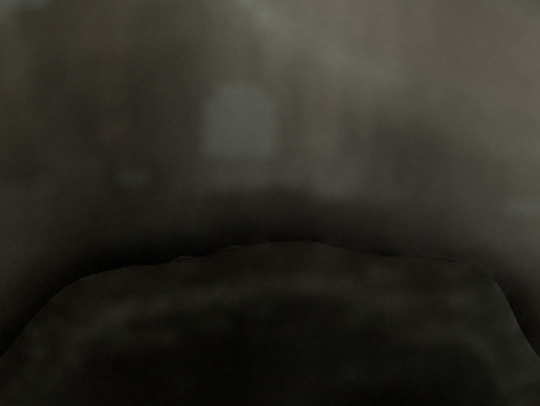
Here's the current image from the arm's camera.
Input: How far away does the point at [57, 303] sit from the point where this was shot, in metres?
Output: 0.097
Input: How far does the camera sit from the point at [289, 227], in metres?
Output: 0.104
Input: How far off is the point at [530, 88] from whoever took this picture, in metres?
Output: 0.101
Input: How much distance separates the camera from the point at [439, 100], in metres?
Output: 0.099
Input: what is distance of the point at [24, 86] to the camera
(in metres)
Output: 0.094
Input: Depth of the point at [389, 227] from the viewer, in metres?
Output: 0.105
Input: Along the viewing direction, how far away is the point at [34, 300], in metres?
Output: 0.105
Input: Kindly provide the distance between the point at [24, 86] and the point at [439, 100]. (in metres)
Output: 0.036
